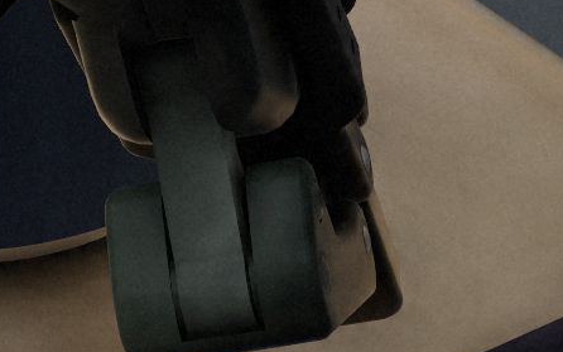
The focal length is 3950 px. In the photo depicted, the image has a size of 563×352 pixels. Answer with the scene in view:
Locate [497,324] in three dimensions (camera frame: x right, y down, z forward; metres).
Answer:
(0.035, 0.024, 0.643)

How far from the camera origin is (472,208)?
2.203 ft

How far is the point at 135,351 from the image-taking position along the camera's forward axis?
0.506m

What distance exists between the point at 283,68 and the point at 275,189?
0.074ft

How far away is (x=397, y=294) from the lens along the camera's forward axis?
60.1 centimetres

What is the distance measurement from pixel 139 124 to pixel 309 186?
2.4 centimetres

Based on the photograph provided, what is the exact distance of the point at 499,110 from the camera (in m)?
0.697

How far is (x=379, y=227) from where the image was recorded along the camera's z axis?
0.589 meters

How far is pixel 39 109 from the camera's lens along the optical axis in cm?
63.8

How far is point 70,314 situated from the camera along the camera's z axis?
65.0 centimetres

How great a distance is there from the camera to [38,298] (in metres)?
0.654

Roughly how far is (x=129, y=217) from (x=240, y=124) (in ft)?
0.062

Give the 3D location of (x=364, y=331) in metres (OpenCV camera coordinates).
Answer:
(0.013, 0.025, 0.643)

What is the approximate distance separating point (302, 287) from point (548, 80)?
0.691 ft

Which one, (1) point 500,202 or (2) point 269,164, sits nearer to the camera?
(2) point 269,164

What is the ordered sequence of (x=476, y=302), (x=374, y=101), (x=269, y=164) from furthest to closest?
(x=374, y=101) > (x=476, y=302) > (x=269, y=164)

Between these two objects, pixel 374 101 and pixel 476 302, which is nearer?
pixel 476 302

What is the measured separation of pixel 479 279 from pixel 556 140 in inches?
1.73

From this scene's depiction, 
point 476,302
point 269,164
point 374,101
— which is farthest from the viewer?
point 374,101

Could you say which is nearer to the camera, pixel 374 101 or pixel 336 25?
pixel 336 25

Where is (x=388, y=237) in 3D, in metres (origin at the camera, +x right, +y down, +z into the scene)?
(0.016, 0.009, 0.599)

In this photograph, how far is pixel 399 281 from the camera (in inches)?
23.73

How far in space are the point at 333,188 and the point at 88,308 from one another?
98mm
